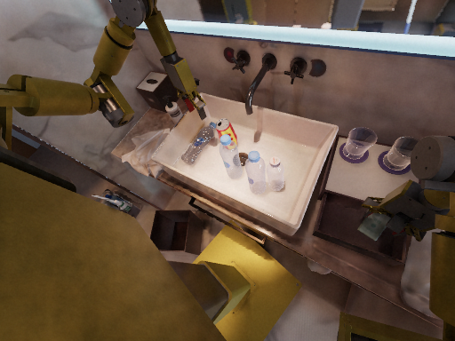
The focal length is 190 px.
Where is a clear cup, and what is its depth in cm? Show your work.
Location: (357, 142)
Edge pixels: (349, 133), (366, 150)
Size in pixels = √((366 − 349)² + (150 − 133)²) = 24 px
Actual size ≈ 7.5 cm
Depth = focal length × actual size / size in pixels = 190 × 7.5 / 24 = 59.4 cm
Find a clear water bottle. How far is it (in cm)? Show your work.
Location: (202, 138)
Edge pixels: (185, 162), (212, 126)
Size in pixels = √((212 − 185)² + (162 − 126)²) = 45 px
Actual size ≈ 20.6 cm
Depth = focal length × actual size / size in pixels = 190 × 20.6 / 45 = 87.0 cm
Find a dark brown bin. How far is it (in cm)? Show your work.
Location: (164, 236)
Edge pixels: (151, 230), (202, 233)
Size in pixels = √((202 − 151)² + (233 − 230)²) = 51 px
Actual size ≈ 36.4 cm
Depth = focal length × actual size / size in pixels = 190 × 36.4 / 51 = 135.6 cm
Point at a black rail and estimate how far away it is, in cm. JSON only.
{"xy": [192, 202], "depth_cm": 95.3}
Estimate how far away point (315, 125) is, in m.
0.674
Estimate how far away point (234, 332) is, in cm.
92.2
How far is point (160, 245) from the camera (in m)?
1.320
